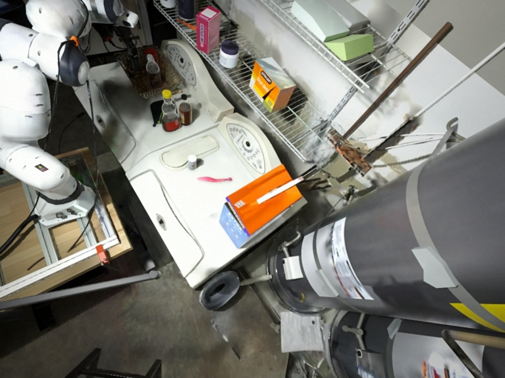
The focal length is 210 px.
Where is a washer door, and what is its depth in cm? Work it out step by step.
Pixel: (168, 230)
Opposite edges: (141, 175), (195, 267)
Size in pixels = sqrt((195 - 141)^2 + (267 - 175)^2) = 107 px
Actual size: about 53.6 cm
Distance from the camera = focal length * actual size / size in pixels = 210 * 53.6 / 107 = 105.2 cm
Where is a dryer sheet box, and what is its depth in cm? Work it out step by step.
Pixel: (265, 75)
Opposite edges: (255, 63), (287, 103)
Size in pixels = sqrt((287 - 255)^2 + (103 - 63)^2) = 51 px
Actual size: about 22.2 cm
Distance from the camera = focal length * actual size / size in pixels = 210 * 22.2 / 51 = 91.4 cm
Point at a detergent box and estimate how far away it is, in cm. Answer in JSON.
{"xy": [275, 185], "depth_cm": 86.1}
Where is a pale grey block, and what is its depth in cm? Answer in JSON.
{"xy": [332, 28], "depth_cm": 64.4}
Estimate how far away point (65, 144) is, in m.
1.944
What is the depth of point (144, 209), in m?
1.870
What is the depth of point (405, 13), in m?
0.697
